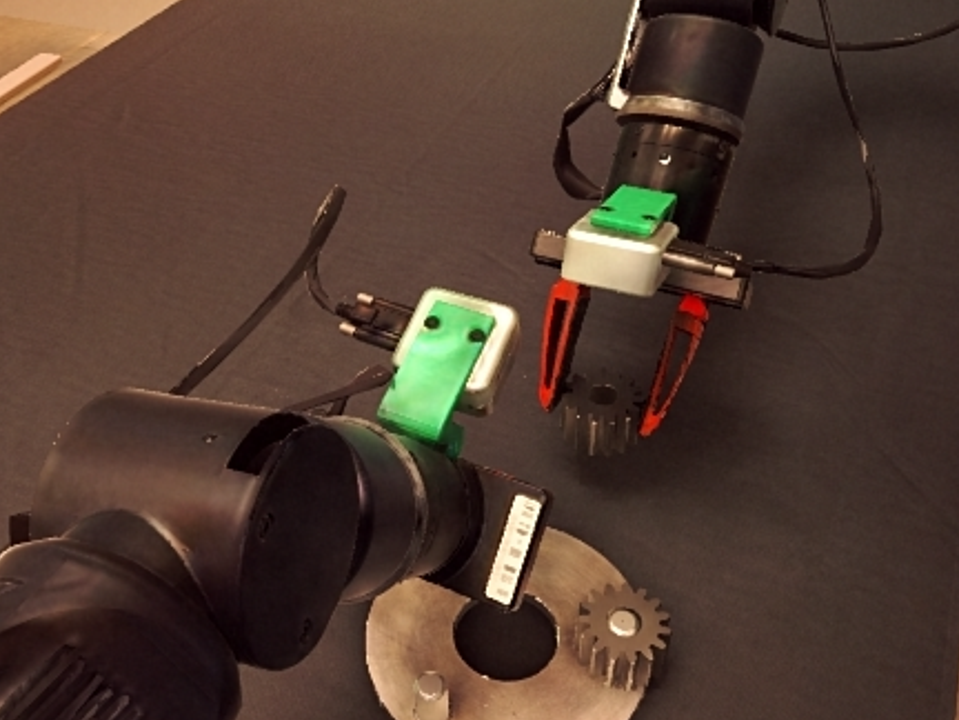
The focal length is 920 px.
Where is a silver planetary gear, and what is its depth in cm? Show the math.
Position in the image: (613, 418)
Endpoints: (592, 455), (608, 376)
Apparent span = √((608 − 592)² + (455 − 376)²) = 81 px
Real span ≈ 4.3 cm
Distance from the camera = focal length × real span / apparent span = 920 × 4.3 / 81 = 48.8 cm
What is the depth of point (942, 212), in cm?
68.1
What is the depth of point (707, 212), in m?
0.447
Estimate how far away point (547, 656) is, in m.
0.444
